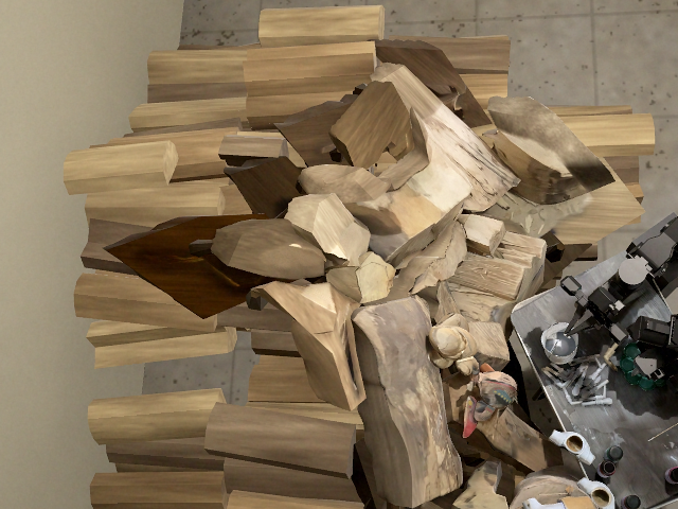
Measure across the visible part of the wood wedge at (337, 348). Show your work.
True size: about 30.4 cm
Opposite edges: (299, 285), (366, 396)
Size in pixels = sqrt((366 - 299)^2 + (396 - 285)^2) = 130 px
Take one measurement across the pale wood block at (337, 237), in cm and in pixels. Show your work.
True size: about 22.0 cm
Opposite edges: (304, 196), (360, 265)
Size in pixels = sqrt((360 - 304)^2 + (265 - 196)^2) = 89 px
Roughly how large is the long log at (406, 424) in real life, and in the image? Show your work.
True size: about 46.3 cm
Opposite edges: (381, 303), (423, 503)
Size in pixels = sqrt((423 - 381)^2 + (503 - 303)^2) = 204 px
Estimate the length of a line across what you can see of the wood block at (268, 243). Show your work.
True size: about 13.9 cm
Opposite edges: (268, 219), (268, 276)
Size in pixels = 276 - 219 = 57 px
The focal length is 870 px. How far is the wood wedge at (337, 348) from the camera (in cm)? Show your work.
Distance = focal length * true size / size in pixels = 870 * 30.4 / 130 = 203.4 cm
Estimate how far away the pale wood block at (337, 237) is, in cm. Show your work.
Distance = focal length * true size / size in pixels = 870 * 22.0 / 89 = 215.1 cm
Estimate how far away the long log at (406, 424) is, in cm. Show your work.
Distance = focal length * true size / size in pixels = 870 * 46.3 / 204 = 197.5 cm
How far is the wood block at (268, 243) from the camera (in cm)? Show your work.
Distance = focal length * true size / size in pixels = 870 * 13.9 / 57 = 212.2 cm
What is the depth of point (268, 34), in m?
2.77
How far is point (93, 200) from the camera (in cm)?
241.9
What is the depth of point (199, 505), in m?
2.48
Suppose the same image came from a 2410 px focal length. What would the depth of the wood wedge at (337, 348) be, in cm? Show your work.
Distance = focal length * true size / size in pixels = 2410 * 30.4 / 130 = 563.6 cm
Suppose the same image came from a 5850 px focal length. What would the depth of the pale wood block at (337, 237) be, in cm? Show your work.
Distance = focal length * true size / size in pixels = 5850 * 22.0 / 89 = 1446.1 cm
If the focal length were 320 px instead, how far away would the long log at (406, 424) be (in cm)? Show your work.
Distance = focal length * true size / size in pixels = 320 * 46.3 / 204 = 72.6 cm
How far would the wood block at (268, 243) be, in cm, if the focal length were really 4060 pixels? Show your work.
Distance = focal length * true size / size in pixels = 4060 * 13.9 / 57 = 990.1 cm
